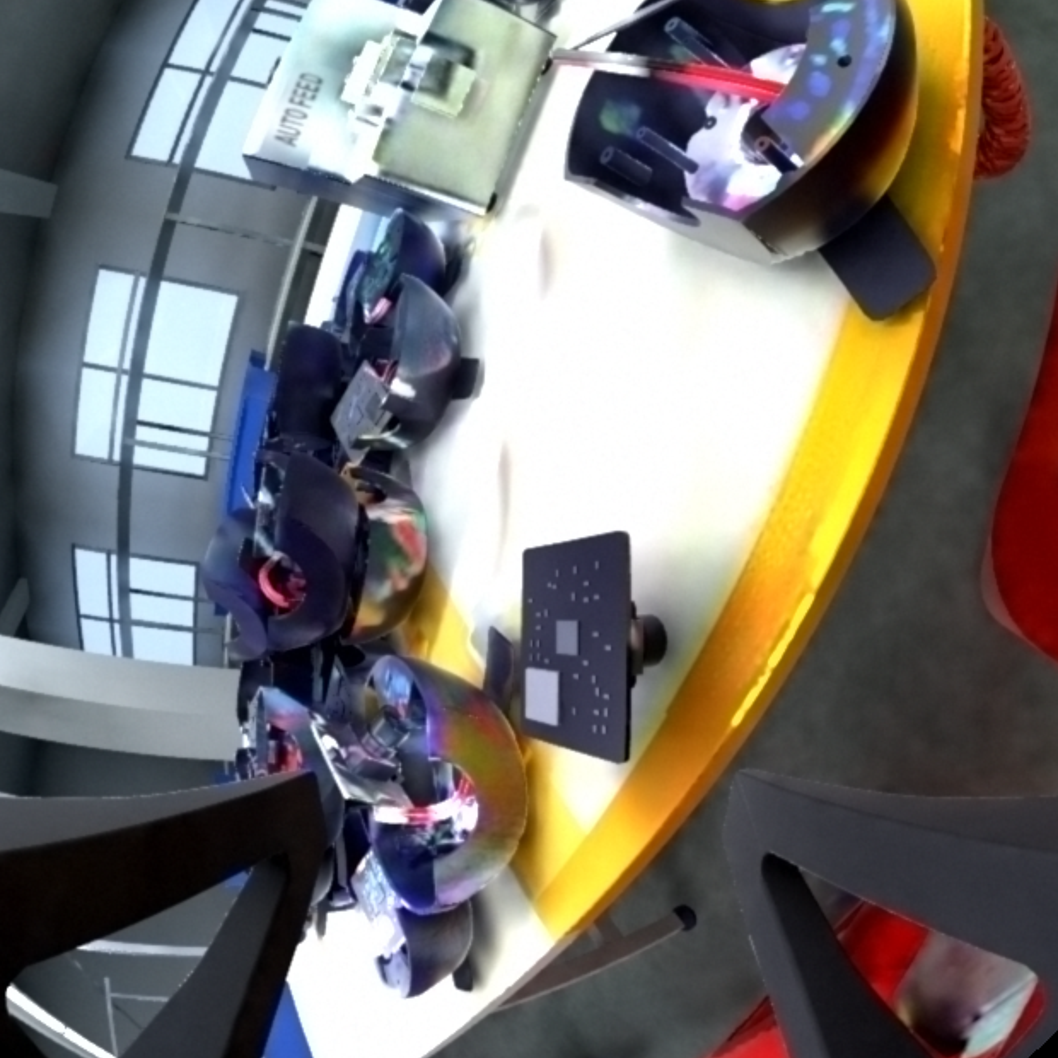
Hey, which is nearer the camera, the circuit board at pixel [563, 622] or the dark housing at pixel [418, 847]? Tell me briefly.
=> The circuit board is closer.
Tell me if the circuit board at pixel [563, 622] would slide into a 59mm opening without touching the sides.
=> Yes
What is the true 3D distance from the dark housing at pixel [418, 847] to the circuit board at pixel [563, 622] in mm? Tell me briefly.
=> They're about 154mm apart.
camera to the machine box at pixel [389, 118] distance pls
I need it in mm. Tell me briefly.
=> Approximately 220mm.
